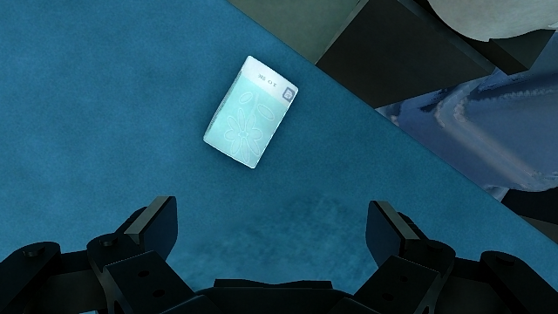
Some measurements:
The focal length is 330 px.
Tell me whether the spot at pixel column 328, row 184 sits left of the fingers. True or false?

false

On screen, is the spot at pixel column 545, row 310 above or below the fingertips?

below

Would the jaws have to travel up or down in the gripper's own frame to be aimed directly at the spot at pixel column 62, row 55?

up

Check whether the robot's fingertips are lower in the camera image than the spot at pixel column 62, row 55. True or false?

true

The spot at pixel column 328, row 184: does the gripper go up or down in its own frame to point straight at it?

down

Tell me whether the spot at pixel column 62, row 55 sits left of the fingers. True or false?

true

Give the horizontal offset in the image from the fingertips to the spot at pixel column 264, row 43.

0.7 centimetres left

